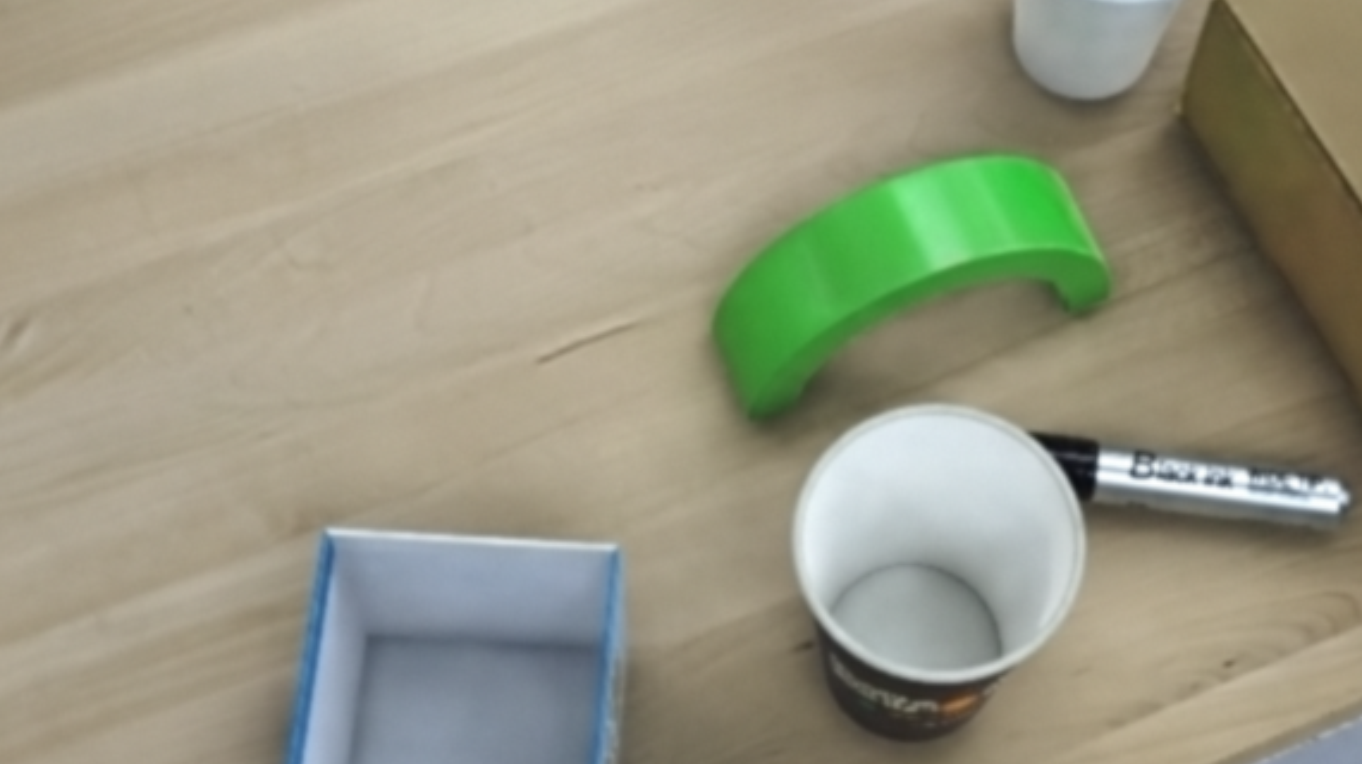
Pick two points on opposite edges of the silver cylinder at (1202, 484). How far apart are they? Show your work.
Real span ≈ 8.8 cm
Opposite edges: (1099, 472), (1347, 503)
Span in the image = √((1347 - 1099)² + (503 - 472)²) = 250 px
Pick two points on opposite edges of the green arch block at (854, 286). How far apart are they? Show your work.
Real span ≈ 13.8 cm
Opposite edges: (714, 335), (1077, 211)
Span in the image = √((1077 - 714)² + (335 - 211)²) = 384 px
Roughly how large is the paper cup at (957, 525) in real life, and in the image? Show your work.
Real span ≈ 10.0 cm
Opposite edges: (822, 660), (1039, 444)
Span in the image = √((1039 - 822)² + (660 - 444)²) = 306 px
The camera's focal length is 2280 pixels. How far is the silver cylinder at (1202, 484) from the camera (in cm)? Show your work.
Distance from the camera = focal length · real span / span in the image = 2280 · 8.8 / 250 = 80.3 cm
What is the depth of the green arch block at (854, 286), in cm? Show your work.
Distance from the camera = focal length · real span / span in the image = 2280 · 13.8 / 384 = 81.9 cm
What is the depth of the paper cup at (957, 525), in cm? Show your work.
Distance from the camera = focal length · real span / span in the image = 2280 · 10.0 / 306 = 74.5 cm
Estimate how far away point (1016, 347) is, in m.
0.844
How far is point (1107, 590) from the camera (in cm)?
80.2
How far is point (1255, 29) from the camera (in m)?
0.815
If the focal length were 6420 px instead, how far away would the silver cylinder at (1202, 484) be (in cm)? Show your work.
Distance from the camera = focal length · real span / span in the image = 6420 · 8.8 / 250 = 226.0 cm
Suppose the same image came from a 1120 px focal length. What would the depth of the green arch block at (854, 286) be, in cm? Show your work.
Distance from the camera = focal length · real span / span in the image = 1120 · 13.8 / 384 = 40.2 cm
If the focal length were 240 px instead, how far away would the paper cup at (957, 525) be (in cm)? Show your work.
Distance from the camera = focal length · real span / span in the image = 240 · 10.0 / 306 = 7.8 cm
